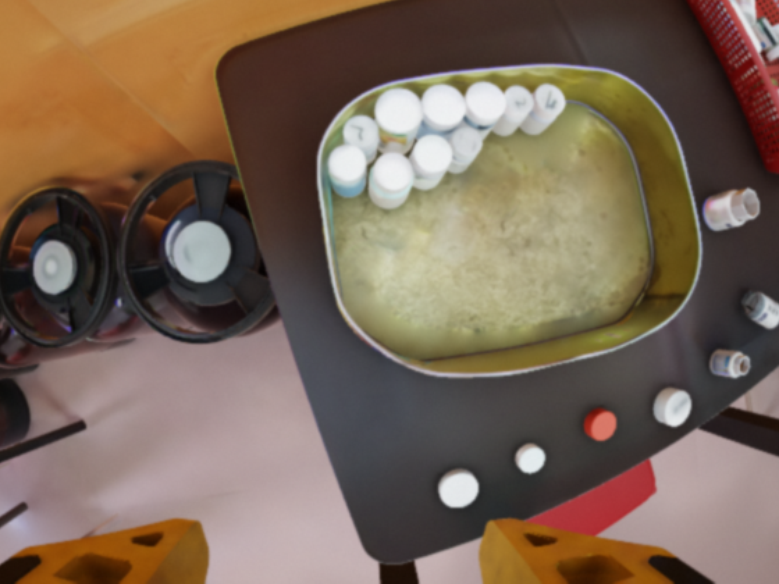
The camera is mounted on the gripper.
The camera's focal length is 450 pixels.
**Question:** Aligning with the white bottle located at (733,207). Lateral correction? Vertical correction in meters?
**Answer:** Right: 0.366 m / up: 0.036 m.

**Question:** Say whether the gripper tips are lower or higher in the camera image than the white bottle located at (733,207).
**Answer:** Lower.

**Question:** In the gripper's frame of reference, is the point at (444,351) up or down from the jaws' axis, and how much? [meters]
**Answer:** Down: 0.091 m.

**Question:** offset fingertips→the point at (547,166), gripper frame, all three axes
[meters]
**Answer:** Right: 0.177 m / up: 0.055 m / forward: 0.307 m.

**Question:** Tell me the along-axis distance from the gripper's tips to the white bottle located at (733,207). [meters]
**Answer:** ~0.249 m.

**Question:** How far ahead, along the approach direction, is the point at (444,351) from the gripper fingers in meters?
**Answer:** ~0.253 m.

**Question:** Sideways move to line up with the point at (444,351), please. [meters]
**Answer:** Right: 0.080 m.

